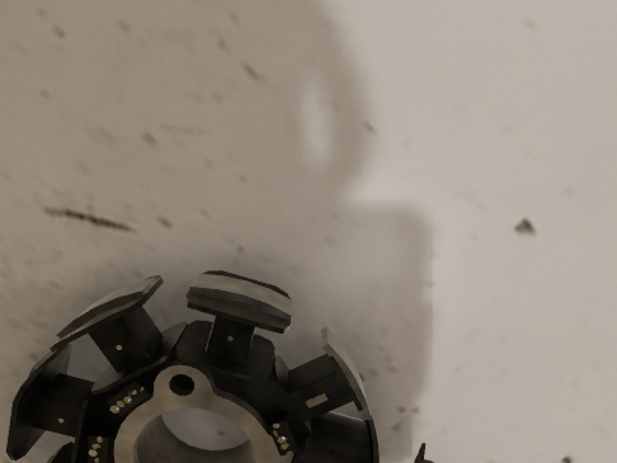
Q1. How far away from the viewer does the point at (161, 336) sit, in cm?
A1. 10.3 cm

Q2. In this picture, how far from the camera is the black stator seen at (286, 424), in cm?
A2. 9.6 cm

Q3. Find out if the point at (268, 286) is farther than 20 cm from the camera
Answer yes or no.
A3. No

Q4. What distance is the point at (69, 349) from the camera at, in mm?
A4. 109 mm

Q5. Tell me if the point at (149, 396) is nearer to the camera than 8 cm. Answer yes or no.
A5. No

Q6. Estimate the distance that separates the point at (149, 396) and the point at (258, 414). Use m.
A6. 0.025 m

